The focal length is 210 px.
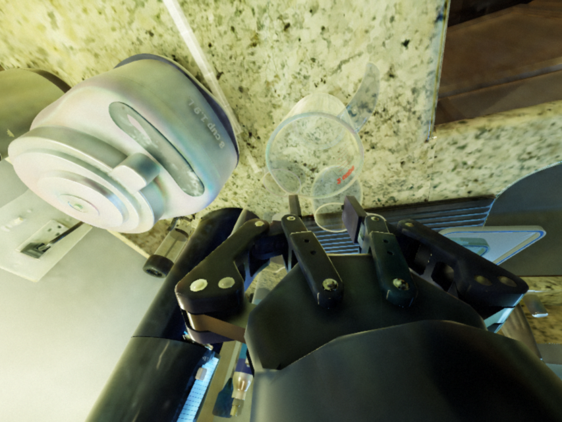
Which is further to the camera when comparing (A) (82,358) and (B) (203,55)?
(A) (82,358)

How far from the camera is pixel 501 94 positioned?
1.139 ft

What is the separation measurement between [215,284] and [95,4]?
408 millimetres

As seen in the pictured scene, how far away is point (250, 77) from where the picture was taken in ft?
0.999

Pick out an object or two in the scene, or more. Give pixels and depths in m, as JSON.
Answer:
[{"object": "clear measuring jug", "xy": [308, 167], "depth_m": 0.323}, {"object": "kitchen appliance", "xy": [119, 128], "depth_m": 0.260}, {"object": "small dark topped grinder", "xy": [162, 261], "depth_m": 0.529}, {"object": "power plug", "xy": [32, 252], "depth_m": 0.384}]

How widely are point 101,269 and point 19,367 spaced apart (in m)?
0.171

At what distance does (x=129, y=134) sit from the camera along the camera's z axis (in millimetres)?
261

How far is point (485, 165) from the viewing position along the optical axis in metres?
0.312

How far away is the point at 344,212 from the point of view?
16.5 centimetres

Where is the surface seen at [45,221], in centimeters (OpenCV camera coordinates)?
(-41.4, 1.9, 42.2)

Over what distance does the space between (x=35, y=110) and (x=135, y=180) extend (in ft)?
0.720

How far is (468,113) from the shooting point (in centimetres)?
34.6

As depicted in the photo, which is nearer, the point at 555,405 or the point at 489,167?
the point at 555,405

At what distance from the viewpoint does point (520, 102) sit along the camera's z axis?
12.39 inches

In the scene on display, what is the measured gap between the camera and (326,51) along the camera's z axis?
0.261 meters

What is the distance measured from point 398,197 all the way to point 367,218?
0.329 m

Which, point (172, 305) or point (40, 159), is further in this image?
point (172, 305)

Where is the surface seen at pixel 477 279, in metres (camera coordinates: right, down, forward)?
(0.080, 0.028, 0.078)
